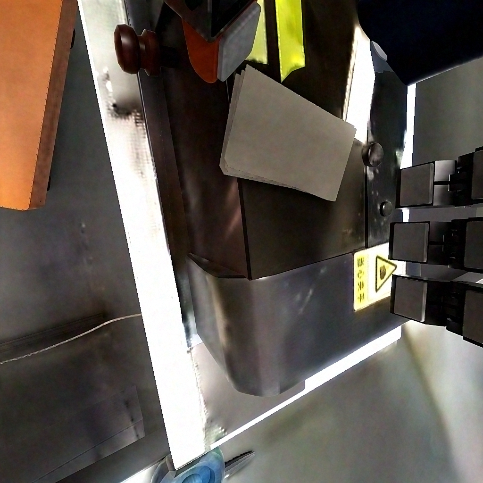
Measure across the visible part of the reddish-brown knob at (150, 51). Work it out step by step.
Physical span ≈ 5.0 cm
Opposite edges: (115, 47), (176, 54)
Apparent span = √((176 - 115)² + (54 - 47)²) = 61 px
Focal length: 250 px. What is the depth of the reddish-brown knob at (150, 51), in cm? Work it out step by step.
Depth = focal length × physical span / apparent span = 250 × 5.0 / 61 = 20.5 cm
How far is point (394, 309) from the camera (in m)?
0.179
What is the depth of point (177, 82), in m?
0.236
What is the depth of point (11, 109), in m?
0.521
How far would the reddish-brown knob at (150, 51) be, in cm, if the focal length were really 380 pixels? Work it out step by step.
Depth = focal length × physical span / apparent span = 380 × 5.0 / 61 = 31.1 cm
